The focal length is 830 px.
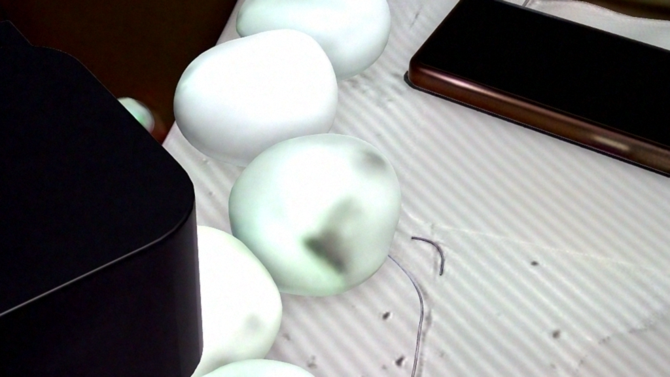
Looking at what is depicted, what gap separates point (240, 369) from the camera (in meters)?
0.228

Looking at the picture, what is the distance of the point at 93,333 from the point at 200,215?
21.5 centimetres

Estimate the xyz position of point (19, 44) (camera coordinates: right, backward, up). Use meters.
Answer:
(-0.047, -0.124, 0.021)

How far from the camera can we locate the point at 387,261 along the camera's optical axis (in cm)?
30.0

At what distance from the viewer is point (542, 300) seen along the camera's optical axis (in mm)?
290

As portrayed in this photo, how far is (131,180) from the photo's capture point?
10.4cm

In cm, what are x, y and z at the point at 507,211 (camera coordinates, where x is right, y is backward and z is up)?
(6.6, -32.1, -0.9)

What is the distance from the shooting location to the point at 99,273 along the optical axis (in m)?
0.093

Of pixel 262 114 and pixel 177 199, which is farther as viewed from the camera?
pixel 262 114

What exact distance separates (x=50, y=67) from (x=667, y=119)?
290 millimetres

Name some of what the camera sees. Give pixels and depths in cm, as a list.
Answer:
- loose long thread (413, 368): 26.5 cm
- white cotton ball (276, 205): 26.3 cm
- black smartphone (513, 41): 38.6 cm

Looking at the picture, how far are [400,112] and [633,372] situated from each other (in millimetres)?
148

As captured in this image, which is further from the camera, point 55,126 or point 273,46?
point 273,46

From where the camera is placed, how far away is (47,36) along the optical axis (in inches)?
48.42

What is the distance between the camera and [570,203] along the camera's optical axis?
0.326 meters

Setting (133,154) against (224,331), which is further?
(224,331)

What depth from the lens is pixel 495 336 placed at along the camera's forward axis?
27.8 cm
